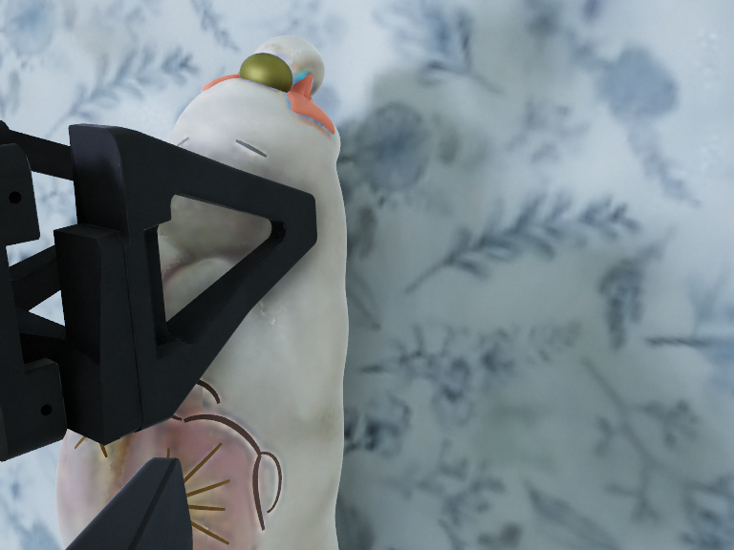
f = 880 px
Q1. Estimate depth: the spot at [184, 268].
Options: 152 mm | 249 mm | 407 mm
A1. 249 mm

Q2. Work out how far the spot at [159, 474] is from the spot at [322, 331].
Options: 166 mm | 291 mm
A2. 166 mm

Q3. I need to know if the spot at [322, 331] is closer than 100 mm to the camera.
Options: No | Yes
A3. No

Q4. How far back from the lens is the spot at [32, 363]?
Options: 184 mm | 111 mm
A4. 184 mm

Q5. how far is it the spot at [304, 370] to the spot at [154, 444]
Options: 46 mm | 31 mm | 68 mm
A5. 46 mm

